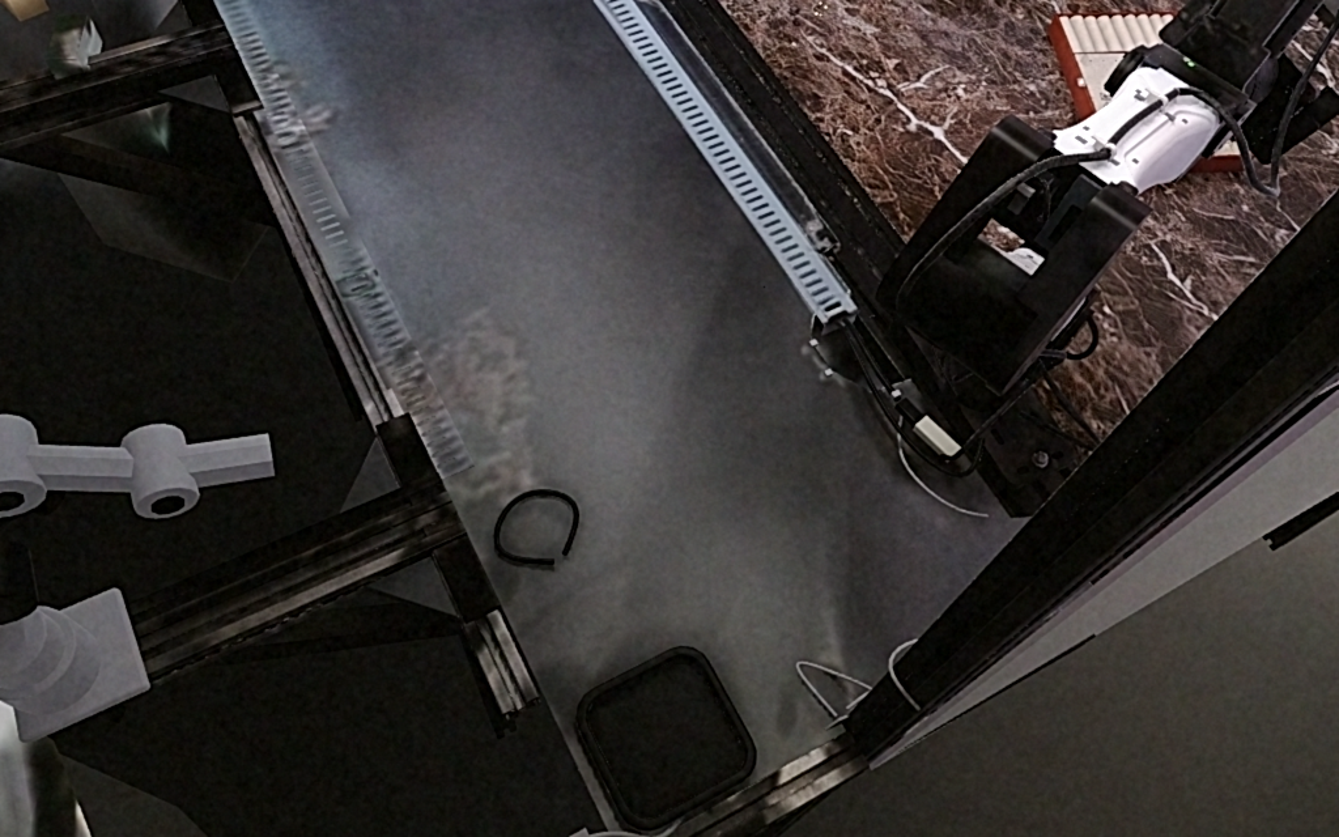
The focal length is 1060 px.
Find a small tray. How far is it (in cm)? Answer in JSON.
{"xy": [689, 747], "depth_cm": 77.7}
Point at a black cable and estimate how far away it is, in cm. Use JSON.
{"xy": [549, 491], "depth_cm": 86.4}
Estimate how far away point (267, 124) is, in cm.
103.6
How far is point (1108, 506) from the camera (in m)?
0.419
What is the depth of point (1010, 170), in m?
0.556
